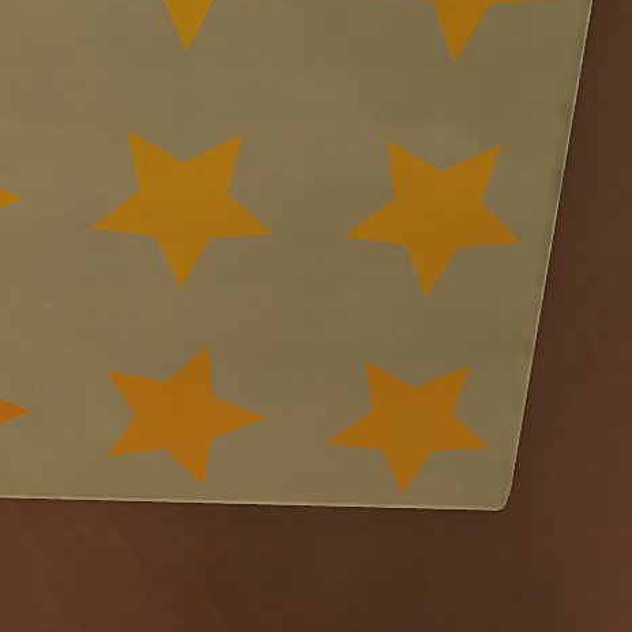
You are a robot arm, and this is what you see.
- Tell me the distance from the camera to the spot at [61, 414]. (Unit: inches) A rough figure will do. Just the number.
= 4
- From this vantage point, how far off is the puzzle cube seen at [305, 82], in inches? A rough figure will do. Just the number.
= 3
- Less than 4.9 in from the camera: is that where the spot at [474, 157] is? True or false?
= true
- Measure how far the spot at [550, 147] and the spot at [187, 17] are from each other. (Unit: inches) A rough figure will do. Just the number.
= 1
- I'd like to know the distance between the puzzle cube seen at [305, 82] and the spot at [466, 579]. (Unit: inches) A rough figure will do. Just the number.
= 4
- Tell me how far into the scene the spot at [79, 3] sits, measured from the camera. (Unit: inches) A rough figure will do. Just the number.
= 3
